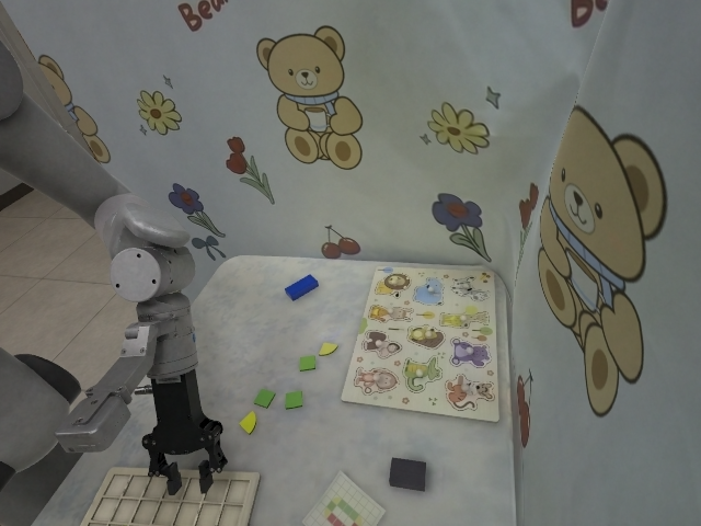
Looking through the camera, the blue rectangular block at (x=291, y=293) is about 76.9 centimeters away.
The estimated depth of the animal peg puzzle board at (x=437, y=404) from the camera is 55.9 centimeters.
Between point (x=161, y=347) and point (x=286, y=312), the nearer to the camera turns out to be point (x=161, y=347).
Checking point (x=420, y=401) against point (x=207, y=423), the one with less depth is point (x=207, y=423).
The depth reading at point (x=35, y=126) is 51.4 centimeters.
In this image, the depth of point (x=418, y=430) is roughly 54.1 centimeters.
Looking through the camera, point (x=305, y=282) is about 78.7 centimeters away.
